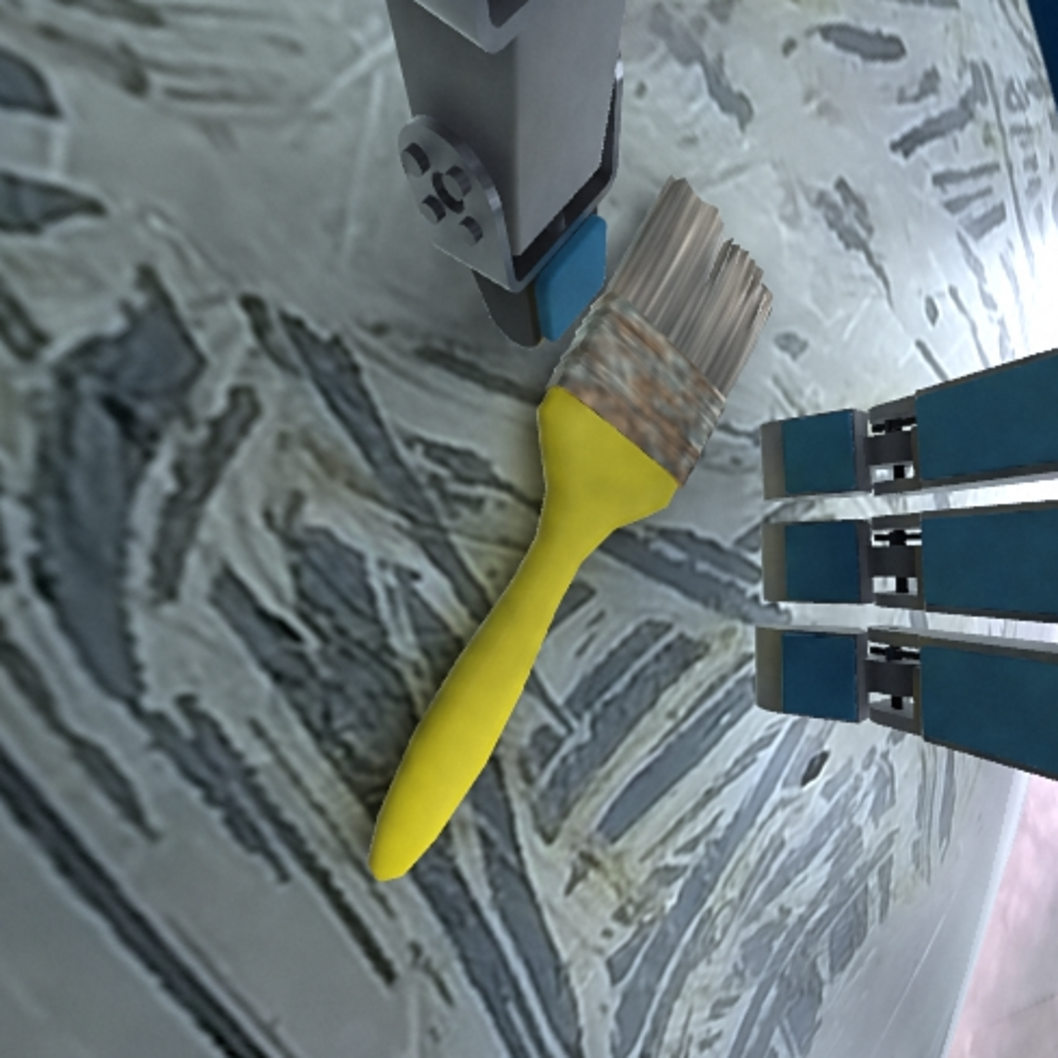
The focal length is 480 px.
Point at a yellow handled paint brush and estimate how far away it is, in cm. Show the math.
Position in the image: (684, 340)
Edges: (395, 877), (722, 222)
Size in the image = √((722 - 395)² + (877 - 222)²) = 732 px
True size ≈ 20.3 cm
Distance from the camera = focal length · true size / size in the image = 480 · 20.3 / 732 = 13.3 cm
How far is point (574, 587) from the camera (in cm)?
14.6
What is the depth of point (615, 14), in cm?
6.6
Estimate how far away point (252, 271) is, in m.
0.103
